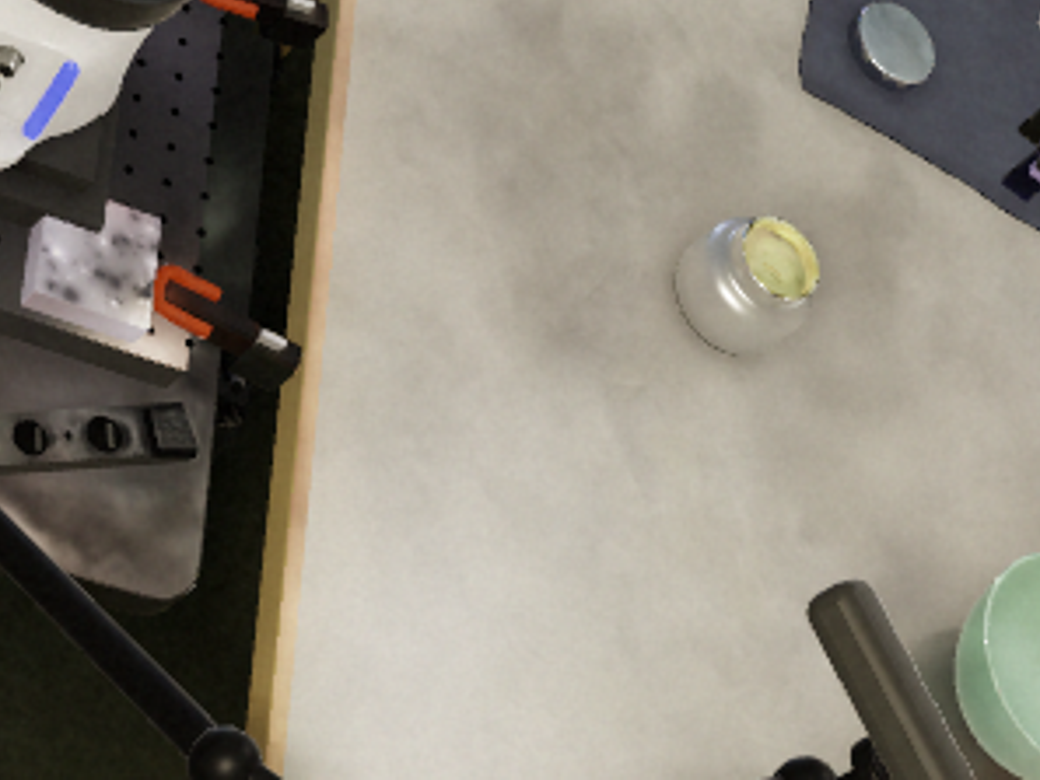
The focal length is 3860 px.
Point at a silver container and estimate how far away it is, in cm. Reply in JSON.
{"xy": [726, 267], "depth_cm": 238.1}
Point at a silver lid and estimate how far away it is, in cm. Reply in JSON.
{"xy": [873, 43], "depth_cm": 258.5}
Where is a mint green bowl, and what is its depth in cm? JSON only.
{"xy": [1038, 701], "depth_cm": 241.1}
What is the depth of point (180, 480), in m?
2.186
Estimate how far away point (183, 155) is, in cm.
225.8
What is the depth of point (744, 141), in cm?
250.5
